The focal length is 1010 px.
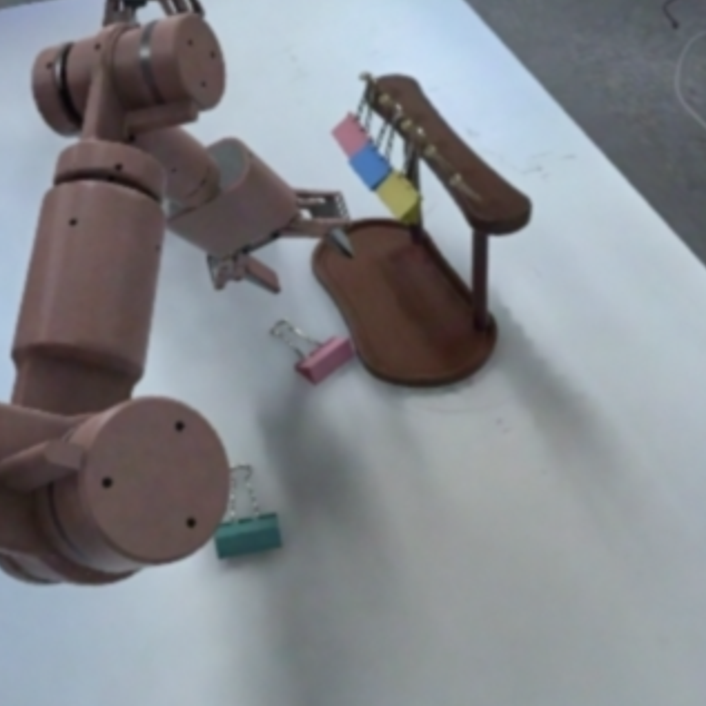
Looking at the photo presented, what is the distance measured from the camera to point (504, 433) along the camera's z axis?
0.875 metres

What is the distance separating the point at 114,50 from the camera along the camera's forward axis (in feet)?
1.820

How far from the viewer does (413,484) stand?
2.767 ft

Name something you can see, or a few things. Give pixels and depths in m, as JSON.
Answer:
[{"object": "wooden key rack", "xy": [435, 312], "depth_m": 0.970}]

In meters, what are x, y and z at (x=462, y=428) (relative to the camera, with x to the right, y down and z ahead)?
(0.093, 0.062, 0.880)

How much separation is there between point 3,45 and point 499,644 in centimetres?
107.9

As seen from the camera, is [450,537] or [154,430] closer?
[154,430]

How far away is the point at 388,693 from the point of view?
727 millimetres

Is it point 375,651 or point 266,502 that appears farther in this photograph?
point 266,502

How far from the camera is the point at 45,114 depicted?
0.578 metres

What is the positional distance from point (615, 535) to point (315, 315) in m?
0.347

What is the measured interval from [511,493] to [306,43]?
2.501 ft

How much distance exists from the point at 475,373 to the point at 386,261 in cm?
16.9

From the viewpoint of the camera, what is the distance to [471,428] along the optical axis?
2.885 feet

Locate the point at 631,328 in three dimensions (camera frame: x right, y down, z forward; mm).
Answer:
(259, -25, 951)

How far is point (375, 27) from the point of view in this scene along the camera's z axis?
1.364 m

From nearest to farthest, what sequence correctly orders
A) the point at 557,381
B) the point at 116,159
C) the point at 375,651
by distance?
the point at 116,159, the point at 375,651, the point at 557,381

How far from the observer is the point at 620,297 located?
3.213ft
